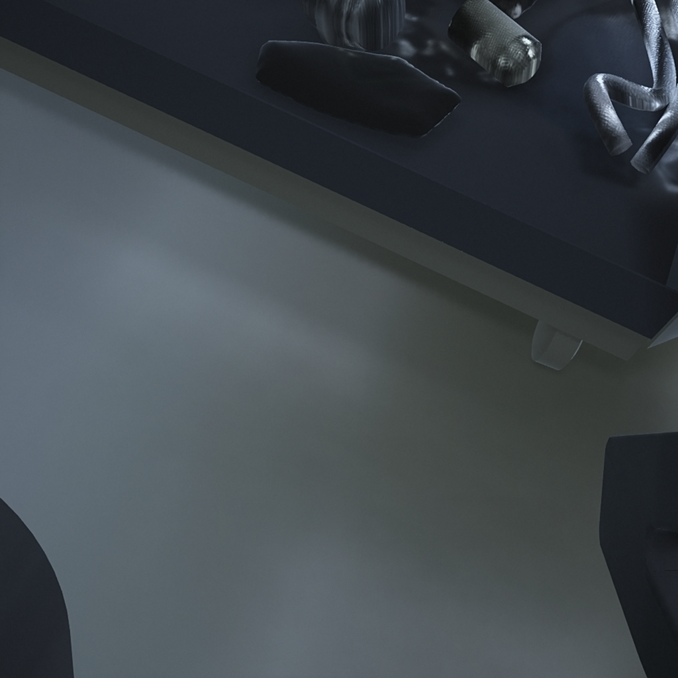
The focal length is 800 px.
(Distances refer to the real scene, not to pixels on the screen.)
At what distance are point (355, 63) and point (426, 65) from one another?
7.7 cm

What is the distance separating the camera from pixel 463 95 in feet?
1.912

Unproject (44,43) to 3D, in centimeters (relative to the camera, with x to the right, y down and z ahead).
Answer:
(-18.3, -18.4, 50.1)

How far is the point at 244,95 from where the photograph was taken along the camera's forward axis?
0.471 m

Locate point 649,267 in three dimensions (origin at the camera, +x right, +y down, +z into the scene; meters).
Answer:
(0.202, -0.047, 0.524)

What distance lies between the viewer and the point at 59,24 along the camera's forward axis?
48.5 cm

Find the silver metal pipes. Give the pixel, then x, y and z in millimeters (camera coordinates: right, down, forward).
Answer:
(594, 88), at (168, -165, 531)

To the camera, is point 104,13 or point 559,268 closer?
point 559,268

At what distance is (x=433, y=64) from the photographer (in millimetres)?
596

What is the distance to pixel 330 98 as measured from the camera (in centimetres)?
52.0

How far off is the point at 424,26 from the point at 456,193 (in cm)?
22.2

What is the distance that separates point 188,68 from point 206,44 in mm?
87

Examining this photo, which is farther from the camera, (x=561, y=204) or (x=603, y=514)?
(x=561, y=204)

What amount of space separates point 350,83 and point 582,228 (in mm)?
180

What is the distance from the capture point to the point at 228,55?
1.798 feet

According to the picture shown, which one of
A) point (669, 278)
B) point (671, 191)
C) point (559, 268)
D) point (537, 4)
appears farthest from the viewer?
point (537, 4)

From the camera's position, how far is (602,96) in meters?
0.527

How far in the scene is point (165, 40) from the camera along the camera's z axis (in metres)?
0.542
